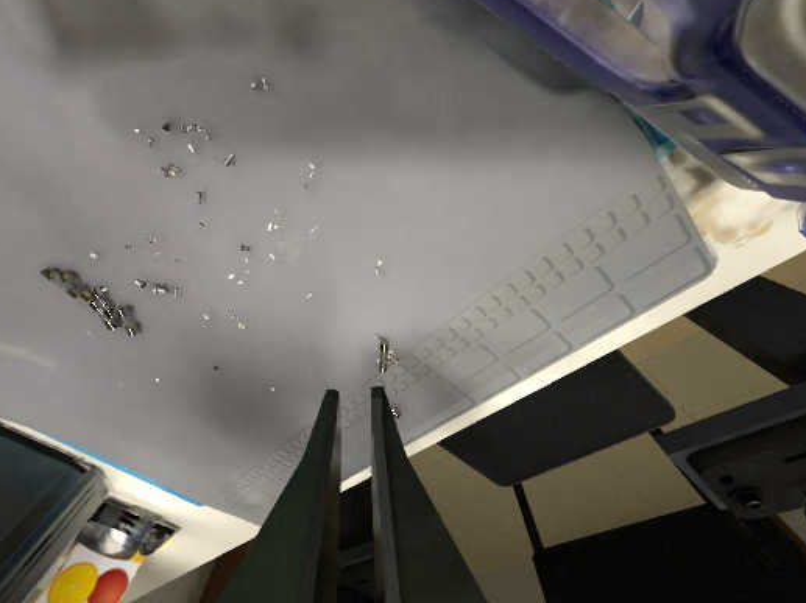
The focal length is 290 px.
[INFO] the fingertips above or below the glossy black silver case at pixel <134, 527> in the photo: Above
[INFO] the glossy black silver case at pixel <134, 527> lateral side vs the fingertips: Left
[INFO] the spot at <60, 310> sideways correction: Left: 17.9 centimeters
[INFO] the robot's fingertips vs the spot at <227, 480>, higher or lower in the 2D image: Higher
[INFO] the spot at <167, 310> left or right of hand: Left
